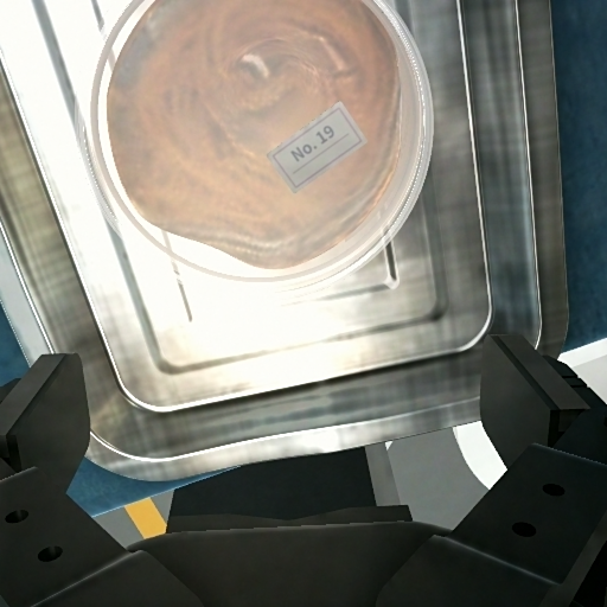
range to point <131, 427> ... 259 millimeters
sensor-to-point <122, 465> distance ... 256 millimeters
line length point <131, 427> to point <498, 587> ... 215 millimeters
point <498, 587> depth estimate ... 62 millimeters
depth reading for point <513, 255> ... 237 millimeters
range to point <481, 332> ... 257 millimeters
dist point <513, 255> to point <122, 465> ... 160 millimeters
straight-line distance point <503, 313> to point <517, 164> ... 57 millimeters
